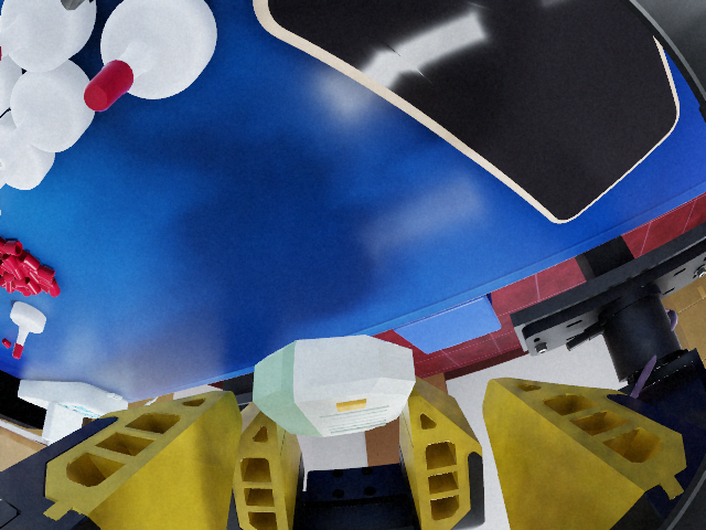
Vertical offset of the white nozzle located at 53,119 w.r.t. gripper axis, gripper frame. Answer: Up: 8.7cm.
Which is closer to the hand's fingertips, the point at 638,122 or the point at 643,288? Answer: The point at 638,122.
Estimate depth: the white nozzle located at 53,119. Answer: 6.9cm.
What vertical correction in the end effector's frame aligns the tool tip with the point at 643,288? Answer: Down: 1.9cm.
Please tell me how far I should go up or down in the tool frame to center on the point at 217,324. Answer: Down: 4.1cm.
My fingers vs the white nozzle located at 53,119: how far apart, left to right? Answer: Left: 9.5cm.
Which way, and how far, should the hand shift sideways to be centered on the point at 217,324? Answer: Left: 9.0cm.
